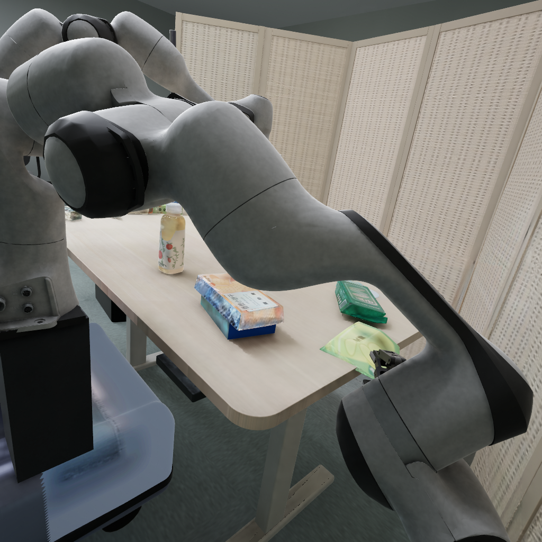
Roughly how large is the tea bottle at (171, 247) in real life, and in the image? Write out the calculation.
Physical size ≈ 16.0 cm
Edge pixels: (170, 274), (173, 213)
Apparent size = sqrt((173 - 170)^2 + (274 - 213)^2) = 61 px
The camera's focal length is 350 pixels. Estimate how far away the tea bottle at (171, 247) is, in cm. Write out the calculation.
Distance = focal length * physical size / apparent size = 350 * 16.0 / 61 = 91.8 cm
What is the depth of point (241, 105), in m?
1.017
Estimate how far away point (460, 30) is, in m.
1.467
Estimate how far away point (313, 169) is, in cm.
217.3
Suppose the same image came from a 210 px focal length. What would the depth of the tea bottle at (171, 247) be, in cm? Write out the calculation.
Distance = focal length * physical size / apparent size = 210 * 16.0 / 61 = 55.1 cm
